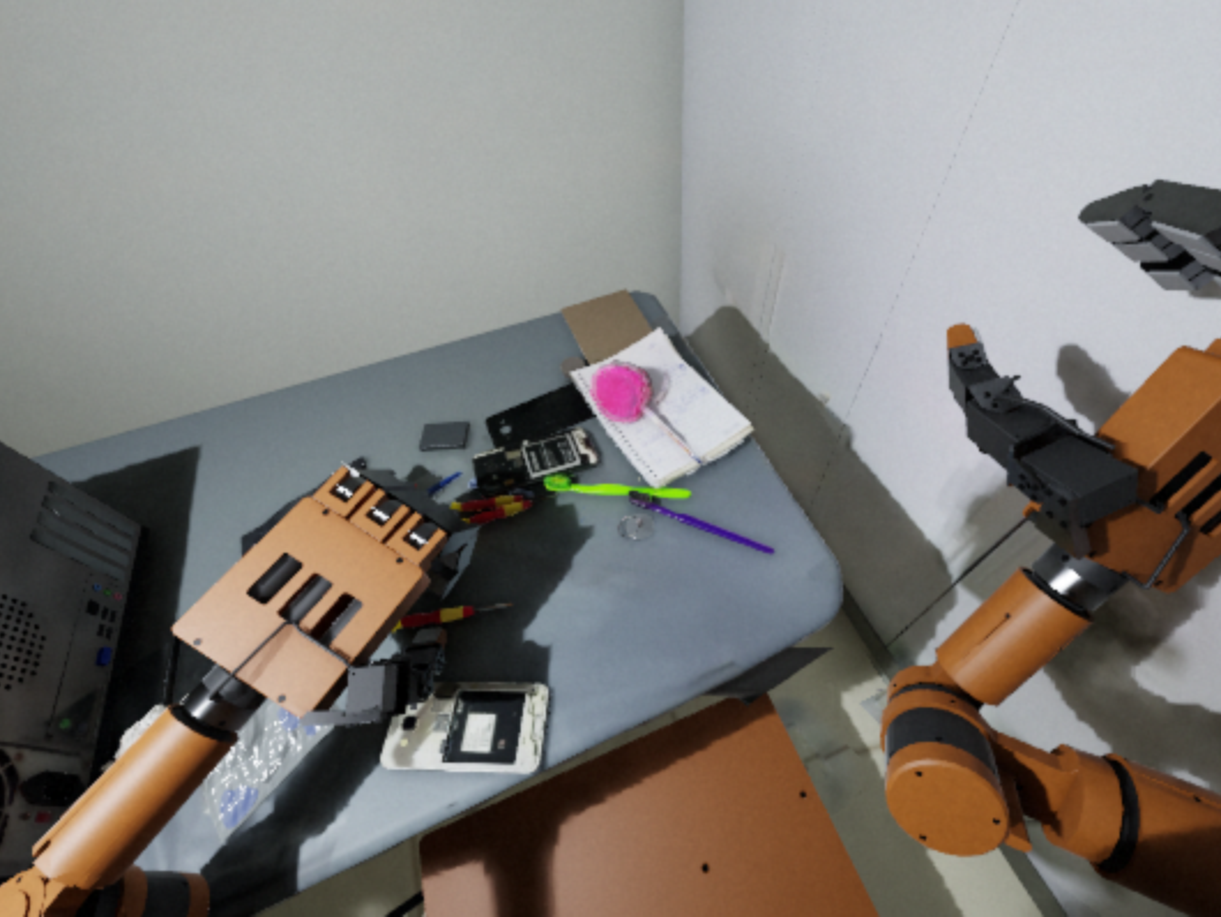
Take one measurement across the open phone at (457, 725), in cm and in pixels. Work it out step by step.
Physical span ≈ 14.6 cm
Endpoints: (389, 724), (545, 728)
Span in the image = √((545 - 389)² + (728 - 724)²) = 156 px
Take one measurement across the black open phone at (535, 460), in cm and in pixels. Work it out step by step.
Physical span ≈ 15.2 cm
Endpoints: (474, 478), (593, 445)
Span in the image = √((593 - 474)² + (478 - 445)²) = 123 px
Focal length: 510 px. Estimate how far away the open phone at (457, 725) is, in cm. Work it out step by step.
Depth = focal length × physical span / span in the image = 510 × 14.6 / 156 = 47.7 cm
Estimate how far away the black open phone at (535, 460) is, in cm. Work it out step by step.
Depth = focal length × physical span / span in the image = 510 × 15.2 / 123 = 63.0 cm
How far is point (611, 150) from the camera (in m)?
1.21
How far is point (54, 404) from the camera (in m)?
1.16
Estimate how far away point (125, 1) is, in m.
0.78
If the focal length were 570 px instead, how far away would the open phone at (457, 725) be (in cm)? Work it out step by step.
Depth = focal length × physical span / span in the image = 570 × 14.6 / 156 = 53.3 cm
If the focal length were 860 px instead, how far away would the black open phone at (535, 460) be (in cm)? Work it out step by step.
Depth = focal length × physical span / span in the image = 860 × 15.2 / 123 = 106.3 cm
